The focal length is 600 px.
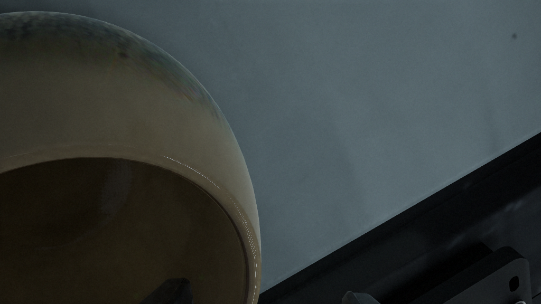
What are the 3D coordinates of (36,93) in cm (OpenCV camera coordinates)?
(-4.3, -1.1, 11.1)

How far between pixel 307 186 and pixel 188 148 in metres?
0.134

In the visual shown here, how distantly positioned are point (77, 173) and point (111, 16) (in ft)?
0.173

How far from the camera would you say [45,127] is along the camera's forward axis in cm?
10.6

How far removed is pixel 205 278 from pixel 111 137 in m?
0.080

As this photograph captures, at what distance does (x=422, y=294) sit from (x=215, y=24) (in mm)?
171

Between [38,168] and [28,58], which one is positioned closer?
[28,58]

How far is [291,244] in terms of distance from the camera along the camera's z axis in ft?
0.855

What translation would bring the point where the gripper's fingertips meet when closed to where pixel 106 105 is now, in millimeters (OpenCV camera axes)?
(-31, -35, -5)

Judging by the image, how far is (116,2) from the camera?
18.6cm

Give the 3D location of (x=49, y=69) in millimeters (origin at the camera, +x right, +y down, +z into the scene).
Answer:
(-43, -16, 117)

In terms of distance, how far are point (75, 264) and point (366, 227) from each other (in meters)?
0.132

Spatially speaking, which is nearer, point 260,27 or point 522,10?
point 260,27

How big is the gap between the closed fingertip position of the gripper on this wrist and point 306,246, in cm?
14.7

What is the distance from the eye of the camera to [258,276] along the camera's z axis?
0.451 ft

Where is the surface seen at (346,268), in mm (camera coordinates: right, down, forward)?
(39, 59, 304)

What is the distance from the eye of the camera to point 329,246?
0.271 meters

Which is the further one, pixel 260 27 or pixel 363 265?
pixel 363 265

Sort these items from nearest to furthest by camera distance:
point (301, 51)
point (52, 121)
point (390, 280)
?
point (52, 121) → point (301, 51) → point (390, 280)

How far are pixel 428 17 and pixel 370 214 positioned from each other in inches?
3.55

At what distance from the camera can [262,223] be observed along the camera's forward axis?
24.9cm

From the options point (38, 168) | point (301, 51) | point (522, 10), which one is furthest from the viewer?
point (522, 10)

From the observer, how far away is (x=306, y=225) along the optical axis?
10.21 inches

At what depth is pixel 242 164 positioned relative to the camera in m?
0.142

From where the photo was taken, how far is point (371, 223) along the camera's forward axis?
10.81 inches

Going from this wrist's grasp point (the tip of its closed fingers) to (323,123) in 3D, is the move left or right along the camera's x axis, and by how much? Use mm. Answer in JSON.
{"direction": "right", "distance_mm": 21}

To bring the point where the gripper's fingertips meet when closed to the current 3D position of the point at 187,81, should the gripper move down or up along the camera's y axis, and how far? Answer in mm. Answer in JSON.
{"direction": "up", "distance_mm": 43}
